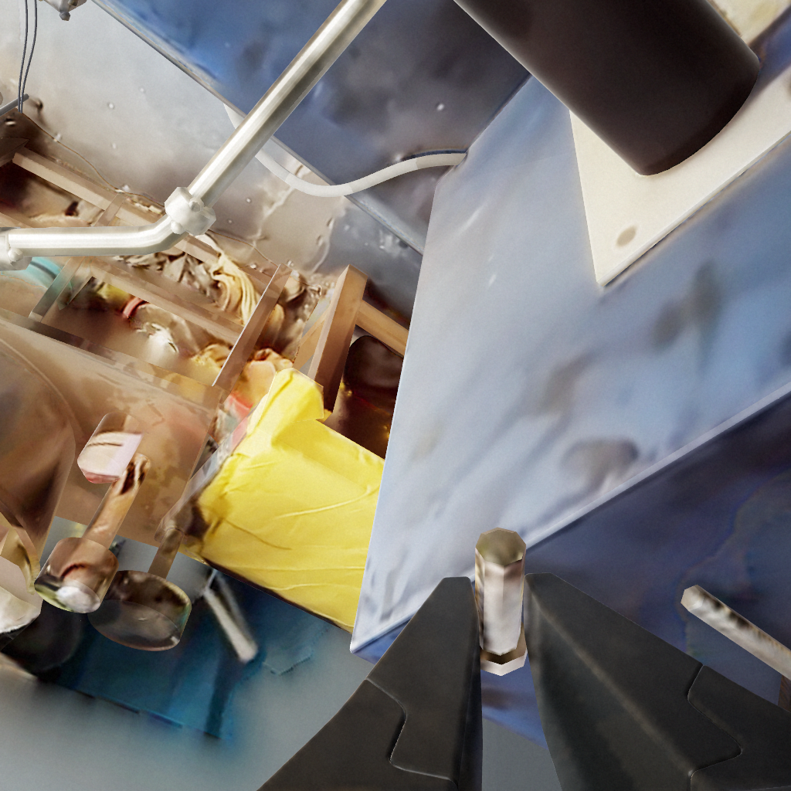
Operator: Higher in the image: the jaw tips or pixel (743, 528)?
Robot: pixel (743, 528)
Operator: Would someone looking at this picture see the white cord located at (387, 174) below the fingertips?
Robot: no
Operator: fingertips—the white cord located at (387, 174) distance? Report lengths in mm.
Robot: 281 mm
